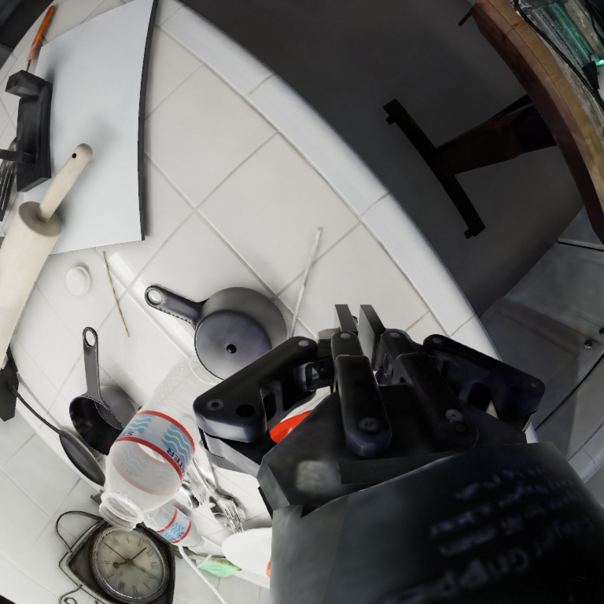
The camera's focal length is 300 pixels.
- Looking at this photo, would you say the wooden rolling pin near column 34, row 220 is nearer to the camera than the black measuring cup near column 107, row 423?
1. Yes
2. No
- 1. Yes
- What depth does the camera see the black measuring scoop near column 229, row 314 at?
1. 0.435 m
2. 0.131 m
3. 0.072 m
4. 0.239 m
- 4. 0.239 m
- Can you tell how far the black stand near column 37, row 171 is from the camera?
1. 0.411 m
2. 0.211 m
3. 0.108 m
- 2. 0.211 m
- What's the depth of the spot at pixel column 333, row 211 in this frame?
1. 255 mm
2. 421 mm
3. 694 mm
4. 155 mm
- 1. 255 mm
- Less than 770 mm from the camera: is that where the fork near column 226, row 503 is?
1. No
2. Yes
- 2. Yes
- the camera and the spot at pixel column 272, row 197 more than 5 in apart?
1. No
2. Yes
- 2. Yes
